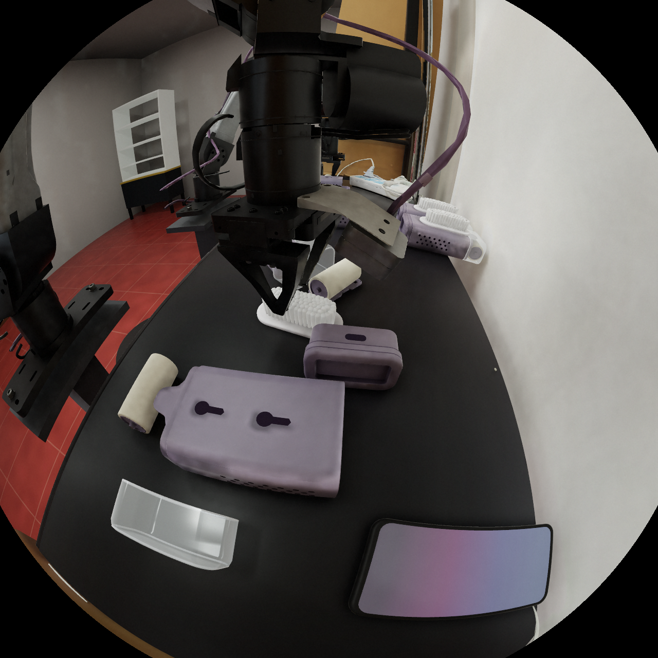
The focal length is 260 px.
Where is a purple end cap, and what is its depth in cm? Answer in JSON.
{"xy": [325, 358], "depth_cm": 18.1}
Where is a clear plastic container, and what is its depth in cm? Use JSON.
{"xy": [206, 535], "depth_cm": 8.7}
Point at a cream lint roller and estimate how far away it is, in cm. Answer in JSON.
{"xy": [136, 414], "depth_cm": 14.4}
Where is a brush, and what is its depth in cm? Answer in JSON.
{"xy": [434, 215], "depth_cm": 37.3}
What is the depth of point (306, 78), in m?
0.102
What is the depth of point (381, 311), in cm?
28.0
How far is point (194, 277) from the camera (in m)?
0.319
